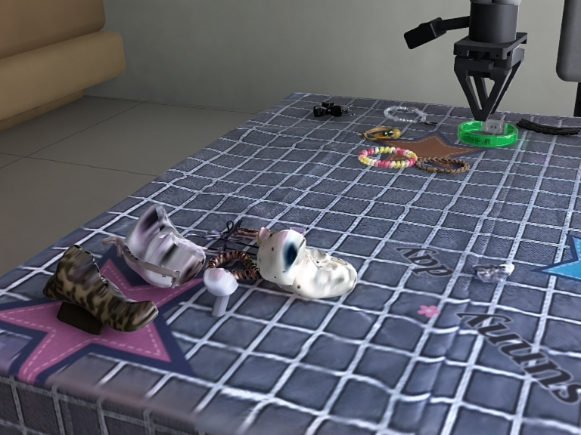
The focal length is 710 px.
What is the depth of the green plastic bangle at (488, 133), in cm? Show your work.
Real size ≈ 7.6 cm
Opposite edges: (457, 133), (517, 133)
Size in pixels = 517 - 457 = 60 px
Distance from the camera = focal length × real size / size in pixels = 710 × 7.6 / 60 = 89.9 cm
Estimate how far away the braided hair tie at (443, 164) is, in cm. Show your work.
Real size ≈ 6.6 cm
Opposite edges: (415, 161), (469, 168)
Size in pixels = √((469 - 415)² + (168 - 161)²) = 54 px
Distance from the camera = focal length × real size / size in pixels = 710 × 6.6 / 54 = 86.8 cm
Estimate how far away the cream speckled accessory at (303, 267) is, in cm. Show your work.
Real size ≈ 8.7 cm
Opposite edges: (260, 244), (350, 292)
Size in pixels = √((350 - 260)² + (292 - 244)²) = 102 px
Distance from the camera = focal length × real size / size in pixels = 710 × 8.7 / 102 = 60.6 cm
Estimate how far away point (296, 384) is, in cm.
50.1
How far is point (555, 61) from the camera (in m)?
2.688
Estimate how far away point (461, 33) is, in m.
2.775
